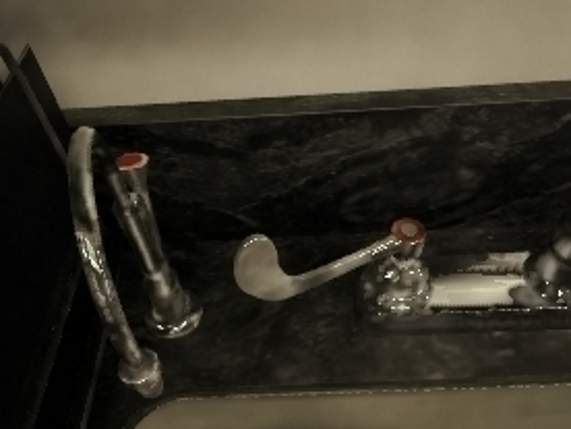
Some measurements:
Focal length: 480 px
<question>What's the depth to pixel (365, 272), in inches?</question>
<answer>Around 11.9 inches.</answer>
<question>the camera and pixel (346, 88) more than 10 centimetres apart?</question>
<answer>Yes.</answer>
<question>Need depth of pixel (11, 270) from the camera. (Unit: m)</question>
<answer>Around 0.199 metres.</answer>
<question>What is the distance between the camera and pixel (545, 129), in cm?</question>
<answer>Around 29.0 centimetres.</answer>
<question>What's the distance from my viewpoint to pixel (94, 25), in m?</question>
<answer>Around 0.261 metres.</answer>
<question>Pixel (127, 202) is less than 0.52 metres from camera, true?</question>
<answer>Yes.</answer>
